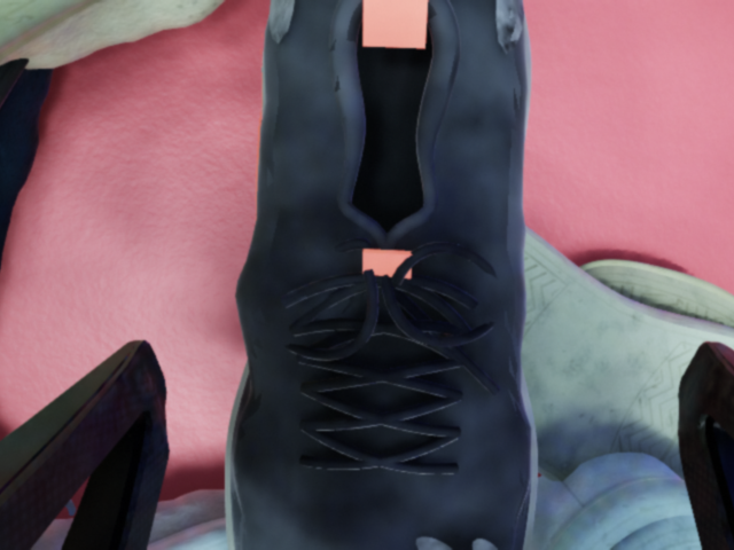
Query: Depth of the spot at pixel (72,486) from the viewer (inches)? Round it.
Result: Approx. 3 in.
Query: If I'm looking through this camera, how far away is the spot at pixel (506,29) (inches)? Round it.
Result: Approx. 6 in.
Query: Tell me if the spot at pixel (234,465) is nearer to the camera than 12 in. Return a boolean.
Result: True
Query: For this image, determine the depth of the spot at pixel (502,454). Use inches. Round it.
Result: Approx. 7 in.
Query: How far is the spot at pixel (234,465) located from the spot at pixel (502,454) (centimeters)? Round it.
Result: Approx. 9 cm.
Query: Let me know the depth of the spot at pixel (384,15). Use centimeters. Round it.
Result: Approx. 15 cm.
